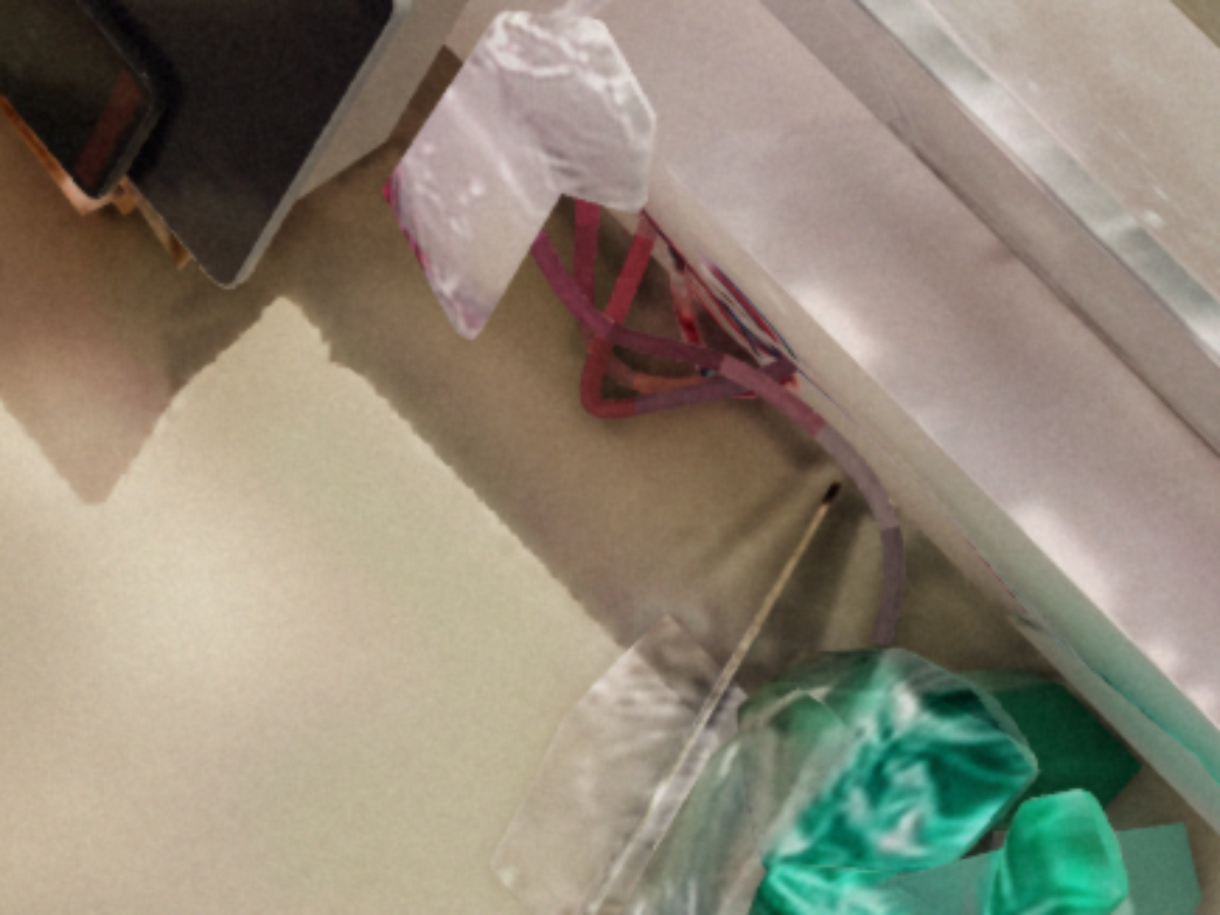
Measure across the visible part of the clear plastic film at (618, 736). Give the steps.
Physical size ≈ 12.6 cm
Opposite edges: (521, 905), (681, 628)
Apparent size = √((681 − 521)² + (905 − 628)²) = 320 px
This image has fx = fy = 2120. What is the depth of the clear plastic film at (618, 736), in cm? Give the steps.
Depth = focal length × physical size ÷ apparent size = 2120 × 12.6 ÷ 320 = 83.5 cm
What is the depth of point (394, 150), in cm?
89.4
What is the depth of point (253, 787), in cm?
84.5
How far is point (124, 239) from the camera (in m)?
0.883
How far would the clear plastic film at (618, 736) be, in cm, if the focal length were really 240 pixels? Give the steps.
Depth = focal length × physical size ÷ apparent size = 240 × 12.6 ÷ 320 = 9.4 cm
